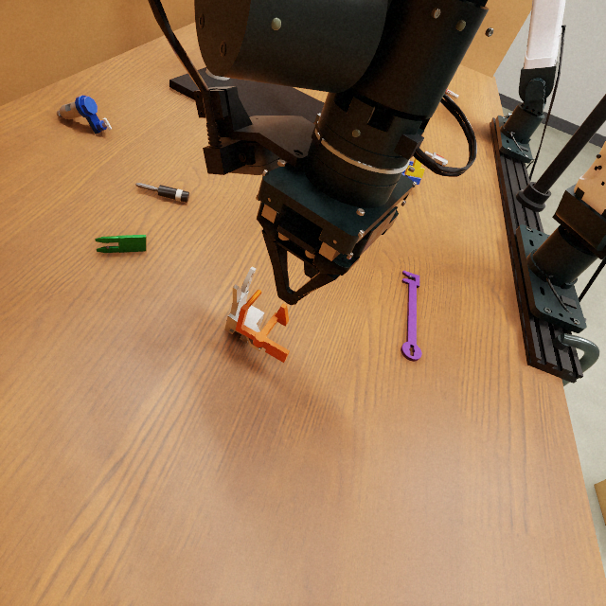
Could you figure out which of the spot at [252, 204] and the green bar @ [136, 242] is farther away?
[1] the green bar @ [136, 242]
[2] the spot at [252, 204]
[2]
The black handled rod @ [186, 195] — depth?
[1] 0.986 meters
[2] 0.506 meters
[2]
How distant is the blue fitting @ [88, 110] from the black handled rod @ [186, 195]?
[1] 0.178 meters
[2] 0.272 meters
[1]
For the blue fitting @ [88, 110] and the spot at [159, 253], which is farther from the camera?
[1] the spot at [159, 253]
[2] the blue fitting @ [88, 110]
[2]
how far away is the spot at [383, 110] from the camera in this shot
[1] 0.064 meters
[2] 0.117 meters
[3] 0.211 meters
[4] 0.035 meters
[3]
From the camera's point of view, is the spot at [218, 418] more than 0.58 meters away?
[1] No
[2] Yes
[1]
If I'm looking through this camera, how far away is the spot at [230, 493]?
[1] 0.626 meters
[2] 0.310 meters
[2]
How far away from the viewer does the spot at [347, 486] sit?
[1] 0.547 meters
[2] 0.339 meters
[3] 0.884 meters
[2]
